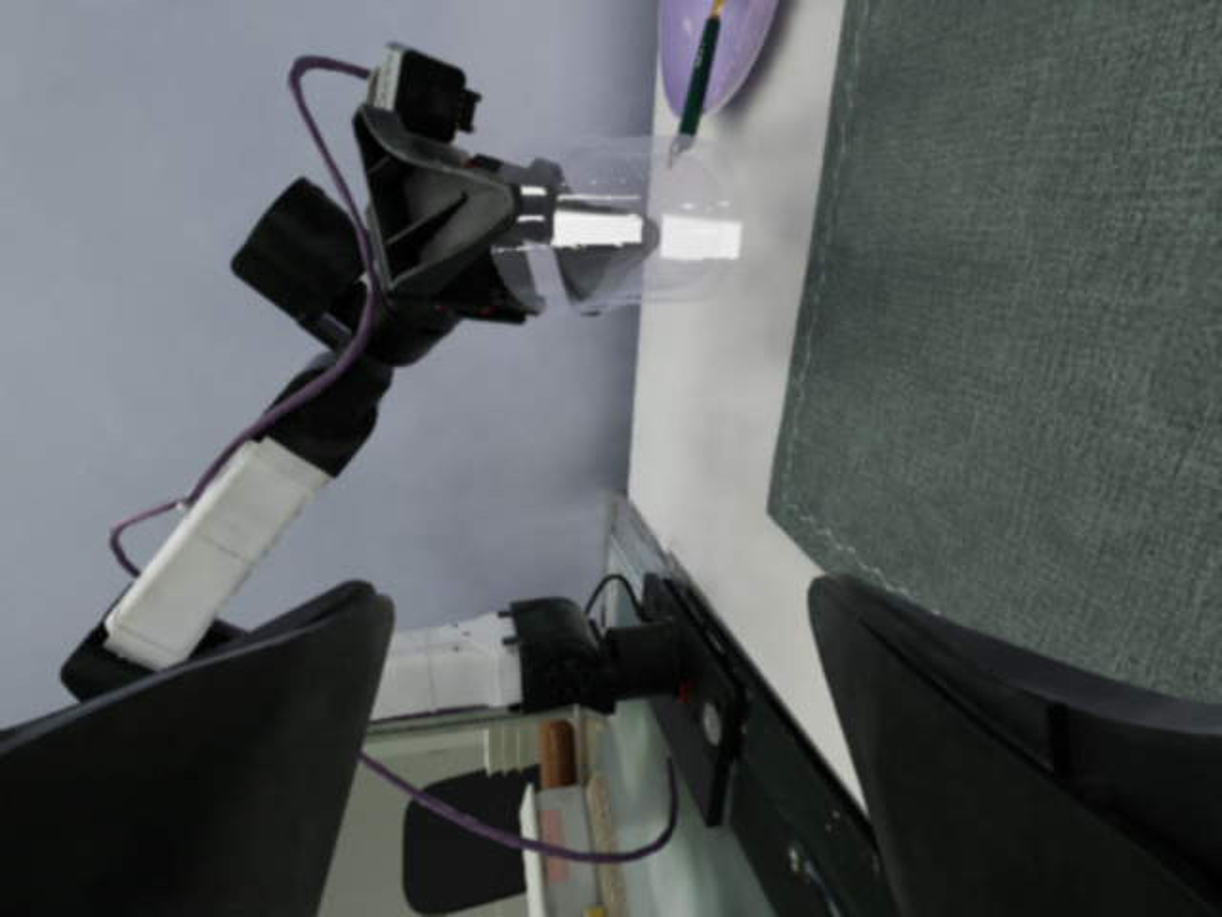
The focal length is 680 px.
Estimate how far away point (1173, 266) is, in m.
0.21
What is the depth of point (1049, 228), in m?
0.25
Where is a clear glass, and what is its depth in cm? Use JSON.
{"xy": [657, 216], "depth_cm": 25.7}
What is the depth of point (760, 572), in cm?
48.0
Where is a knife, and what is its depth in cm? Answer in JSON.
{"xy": [711, 33], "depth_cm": 46.5}
